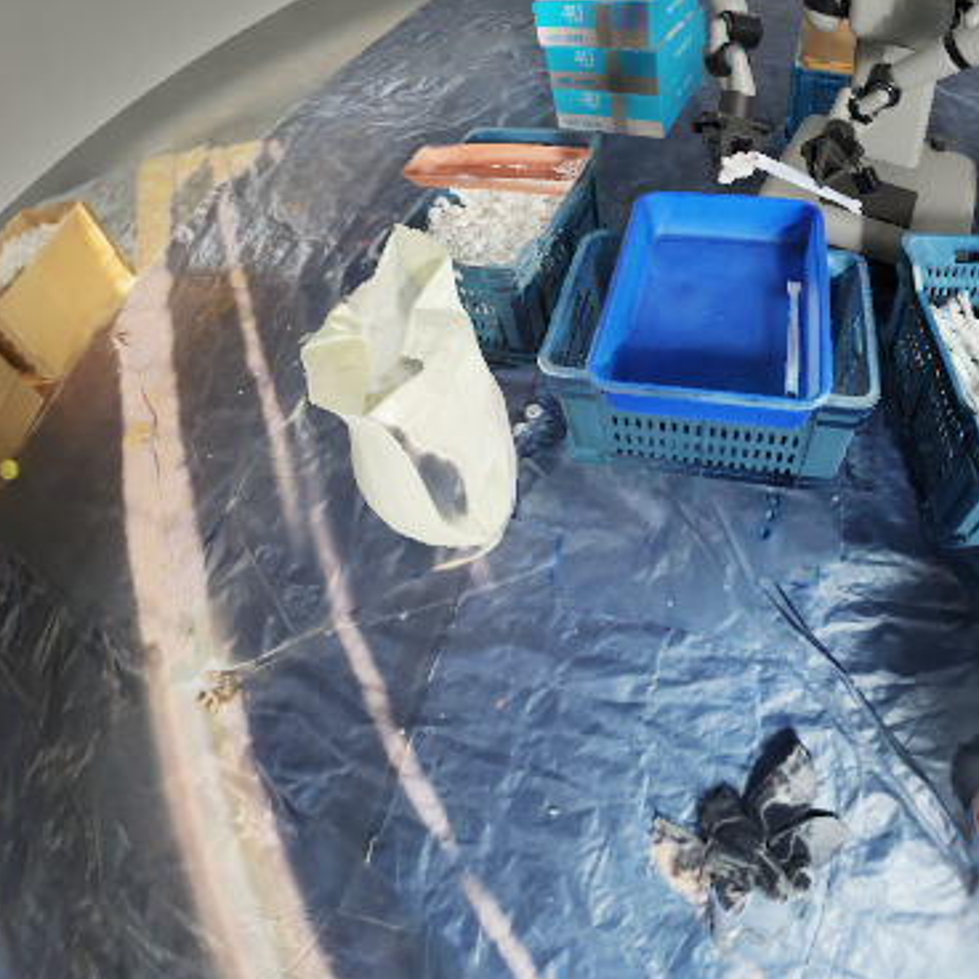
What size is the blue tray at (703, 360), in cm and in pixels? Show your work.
Real size ≈ 32.3 cm
Edges: (607, 295), (829, 317)
Size in the image = √((829 − 607)² + (317 − 295)²) = 223 px
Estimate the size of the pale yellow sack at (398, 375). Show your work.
Real size ≈ 46.6 cm
Edges: (363, 284), (463, 544)
Size in the image = √((463 − 363)² + (544 − 284)²) = 279 px
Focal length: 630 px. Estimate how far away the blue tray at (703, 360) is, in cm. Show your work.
Depth = focal length × real size ÷ size in the image = 630 × 32.3 ÷ 223 = 91.3 cm
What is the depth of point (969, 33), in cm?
68.2
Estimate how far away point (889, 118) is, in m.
1.073
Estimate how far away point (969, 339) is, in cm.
99.7
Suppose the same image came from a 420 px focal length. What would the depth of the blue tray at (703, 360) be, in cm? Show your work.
Depth = focal length × real size ÷ size in the image = 420 × 32.3 ÷ 223 = 60.8 cm
